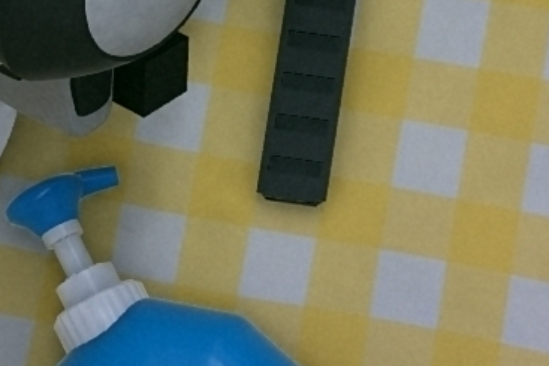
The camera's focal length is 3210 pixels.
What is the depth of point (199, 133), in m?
1.336
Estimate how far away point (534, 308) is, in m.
1.312
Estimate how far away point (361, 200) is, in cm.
132.5
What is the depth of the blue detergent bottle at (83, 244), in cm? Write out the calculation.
Actual span ≈ 6.4 cm
Edge pixels: (53, 176), (116, 319)
Span in pixels = sqrt((116 - 53)^2 + (319 - 176)^2) = 156 px
Distance from the camera = focal length * actual span / span in pixels = 3210 * 6.4 / 156 = 131.7 cm
